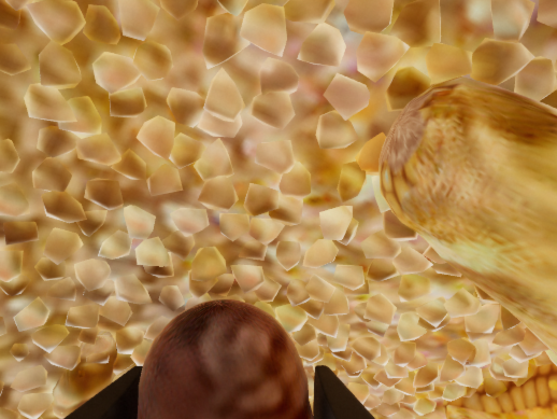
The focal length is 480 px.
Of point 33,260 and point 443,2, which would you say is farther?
point 33,260

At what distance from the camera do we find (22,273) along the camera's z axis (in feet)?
0.327

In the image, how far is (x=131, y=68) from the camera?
0.267 ft

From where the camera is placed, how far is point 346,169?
8.8 centimetres

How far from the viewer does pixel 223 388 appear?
0.283 ft

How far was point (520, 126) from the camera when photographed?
0.069 meters

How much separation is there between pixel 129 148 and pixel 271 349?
0.048 metres

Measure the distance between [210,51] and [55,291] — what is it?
0.064 metres

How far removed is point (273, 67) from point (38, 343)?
0.082m

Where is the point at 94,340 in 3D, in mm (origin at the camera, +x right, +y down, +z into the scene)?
(-44, 32, 115)

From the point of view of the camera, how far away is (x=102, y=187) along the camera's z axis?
0.088 meters

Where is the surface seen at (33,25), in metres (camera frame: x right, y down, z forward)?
(-0.040, -0.030, 0.076)

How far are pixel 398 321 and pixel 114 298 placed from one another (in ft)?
0.237

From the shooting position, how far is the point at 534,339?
0.117 m

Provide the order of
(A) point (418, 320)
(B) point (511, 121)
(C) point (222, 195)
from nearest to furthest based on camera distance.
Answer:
1. (B) point (511, 121)
2. (C) point (222, 195)
3. (A) point (418, 320)

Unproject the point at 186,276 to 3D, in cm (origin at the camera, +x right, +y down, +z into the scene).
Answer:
(-2.2, 1.6, 11.2)

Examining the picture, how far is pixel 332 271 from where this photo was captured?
0.370 ft

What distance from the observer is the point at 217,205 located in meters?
0.094

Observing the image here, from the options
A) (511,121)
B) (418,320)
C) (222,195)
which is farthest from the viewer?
(418,320)

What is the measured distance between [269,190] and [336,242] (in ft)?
0.074

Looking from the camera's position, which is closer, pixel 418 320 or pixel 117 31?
pixel 117 31

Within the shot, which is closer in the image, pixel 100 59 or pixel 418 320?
pixel 100 59

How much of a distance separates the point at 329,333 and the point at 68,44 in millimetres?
90
